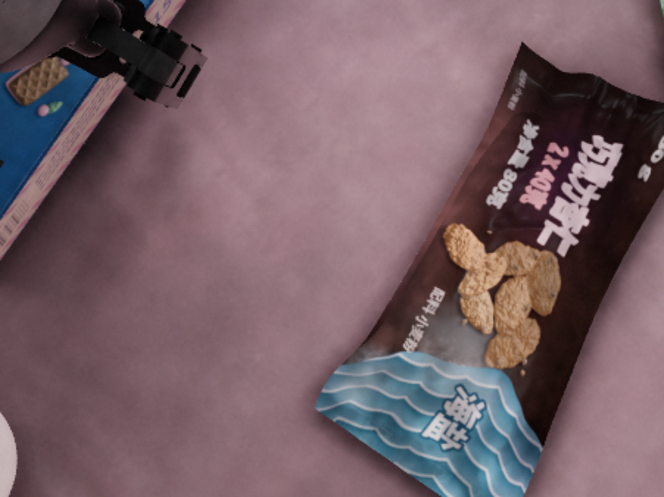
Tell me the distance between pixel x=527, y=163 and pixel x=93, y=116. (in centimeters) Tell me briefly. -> I'd say 20.3 cm.
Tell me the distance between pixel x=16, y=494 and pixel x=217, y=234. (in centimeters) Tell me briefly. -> I'd say 14.9 cm.
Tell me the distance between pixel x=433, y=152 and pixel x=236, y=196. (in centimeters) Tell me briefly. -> I'd say 9.9 cm.
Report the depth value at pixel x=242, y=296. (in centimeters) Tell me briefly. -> The camera is 53.4 cm from pixel x=242, y=296.
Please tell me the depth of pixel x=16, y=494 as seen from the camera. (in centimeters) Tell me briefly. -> Depth: 50.4 cm.
